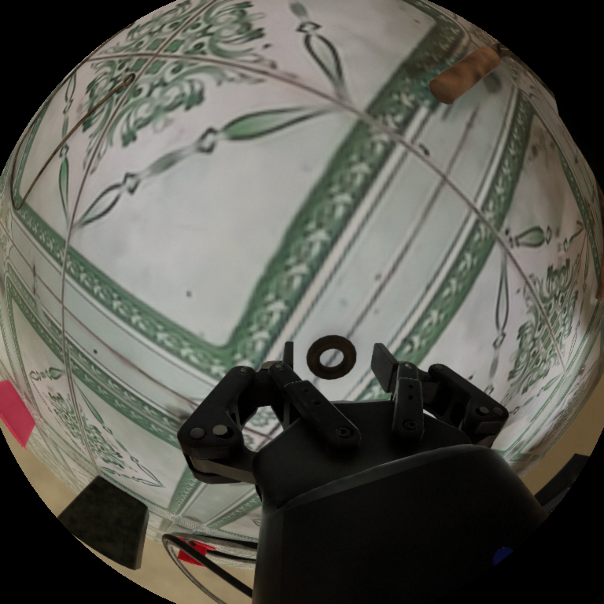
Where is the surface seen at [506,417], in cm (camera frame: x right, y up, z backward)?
(9.1, -5.1, -6.1)

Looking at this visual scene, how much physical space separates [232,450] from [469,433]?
0.097m

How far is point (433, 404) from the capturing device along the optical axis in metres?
0.110

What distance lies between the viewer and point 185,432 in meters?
0.062

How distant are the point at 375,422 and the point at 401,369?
1.85 inches

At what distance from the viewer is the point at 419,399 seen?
3.11 inches

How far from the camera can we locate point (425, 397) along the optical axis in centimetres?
11.1

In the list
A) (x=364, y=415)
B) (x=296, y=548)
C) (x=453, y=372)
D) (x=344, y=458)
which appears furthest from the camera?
(x=453, y=372)

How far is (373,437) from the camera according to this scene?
68 millimetres

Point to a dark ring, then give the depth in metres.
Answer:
[345,368], 0.171 metres

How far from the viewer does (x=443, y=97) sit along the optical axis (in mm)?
103

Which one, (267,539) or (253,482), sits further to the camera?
(253,482)

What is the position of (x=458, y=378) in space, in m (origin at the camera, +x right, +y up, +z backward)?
(0.085, -0.042, -0.097)

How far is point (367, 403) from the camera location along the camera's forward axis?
89 mm

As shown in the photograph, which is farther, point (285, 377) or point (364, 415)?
point (285, 377)

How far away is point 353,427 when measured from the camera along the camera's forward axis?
0.218ft
